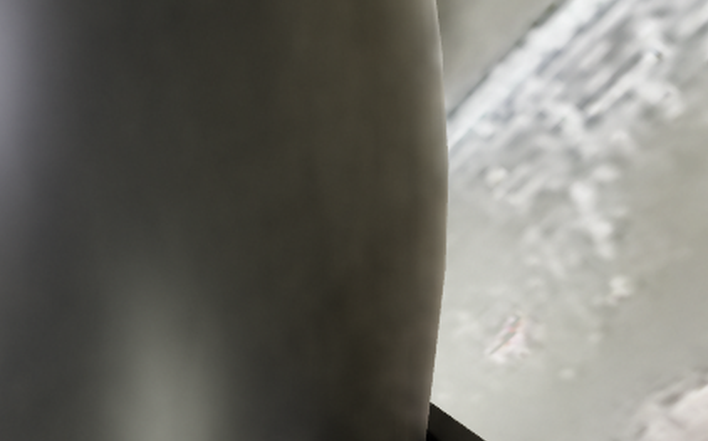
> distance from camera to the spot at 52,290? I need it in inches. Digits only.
1.8
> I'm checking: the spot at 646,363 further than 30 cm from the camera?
No
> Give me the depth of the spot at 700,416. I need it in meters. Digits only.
0.188
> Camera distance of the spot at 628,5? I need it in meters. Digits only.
0.141
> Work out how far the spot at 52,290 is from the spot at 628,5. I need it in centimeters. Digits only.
12.9
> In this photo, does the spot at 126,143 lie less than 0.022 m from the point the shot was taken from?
No
